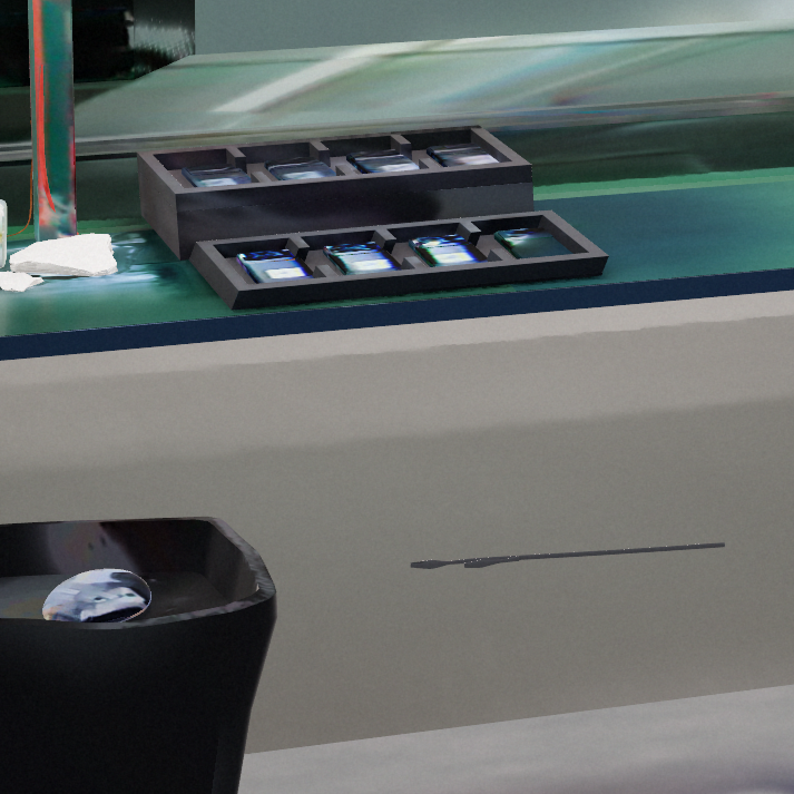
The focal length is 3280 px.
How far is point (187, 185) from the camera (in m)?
4.33
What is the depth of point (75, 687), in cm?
372.1
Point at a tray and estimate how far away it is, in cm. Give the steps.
Location: (219, 258)
Endpoints: (202, 277), (592, 242)
Apparent size = sqrt((592 - 202)**2 + (277 - 242)**2) = 392 px
Real size ~ 50.4 cm
Depth = focal length * real size / apparent size = 3280 * 50.4 / 392 = 421.7 cm
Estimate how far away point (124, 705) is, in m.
3.74
